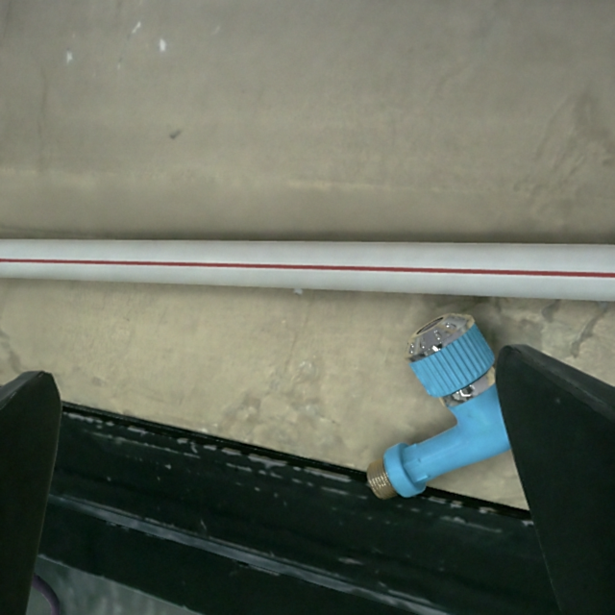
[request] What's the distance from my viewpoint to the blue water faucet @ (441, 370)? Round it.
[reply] 34 centimetres
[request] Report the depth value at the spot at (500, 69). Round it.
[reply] 35 centimetres
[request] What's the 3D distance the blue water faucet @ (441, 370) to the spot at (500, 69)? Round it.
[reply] 15 centimetres
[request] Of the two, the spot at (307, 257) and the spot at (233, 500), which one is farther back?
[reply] The spot at (233, 500)
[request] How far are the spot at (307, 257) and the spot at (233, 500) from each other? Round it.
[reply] 16 centimetres
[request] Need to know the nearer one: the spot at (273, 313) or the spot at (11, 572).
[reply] The spot at (11, 572)
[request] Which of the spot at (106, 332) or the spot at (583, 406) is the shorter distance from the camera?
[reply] The spot at (583, 406)
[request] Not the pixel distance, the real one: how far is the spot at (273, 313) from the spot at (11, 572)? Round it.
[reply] 30 centimetres
